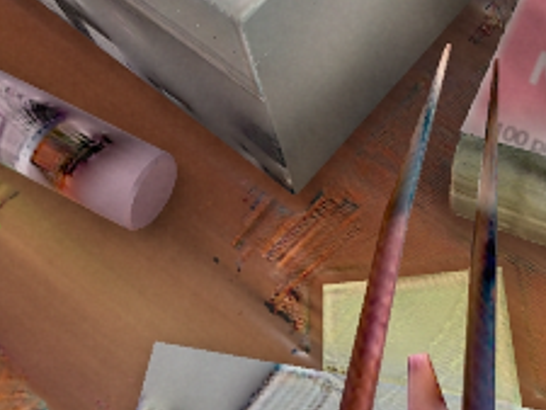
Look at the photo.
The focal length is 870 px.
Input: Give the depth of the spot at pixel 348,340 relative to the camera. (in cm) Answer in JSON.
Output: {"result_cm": 28.5}
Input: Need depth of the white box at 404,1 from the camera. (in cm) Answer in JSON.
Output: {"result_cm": 27.1}
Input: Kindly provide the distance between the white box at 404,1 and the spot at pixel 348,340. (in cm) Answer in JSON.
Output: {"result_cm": 11.0}
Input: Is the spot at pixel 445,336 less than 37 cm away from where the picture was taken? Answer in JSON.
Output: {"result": true}
